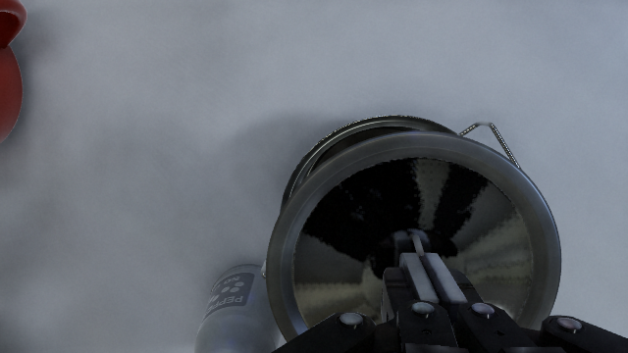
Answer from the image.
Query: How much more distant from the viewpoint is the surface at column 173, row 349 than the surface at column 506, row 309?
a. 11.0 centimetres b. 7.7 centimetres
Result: a. 11.0 centimetres
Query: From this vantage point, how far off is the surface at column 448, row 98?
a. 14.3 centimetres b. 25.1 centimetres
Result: b. 25.1 centimetres
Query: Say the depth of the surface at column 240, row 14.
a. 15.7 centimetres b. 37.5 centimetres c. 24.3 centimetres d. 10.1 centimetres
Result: c. 24.3 centimetres
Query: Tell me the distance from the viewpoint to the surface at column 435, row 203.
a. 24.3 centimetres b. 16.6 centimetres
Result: b. 16.6 centimetres
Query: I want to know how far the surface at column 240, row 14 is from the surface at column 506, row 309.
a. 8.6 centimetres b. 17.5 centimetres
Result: b. 17.5 centimetres
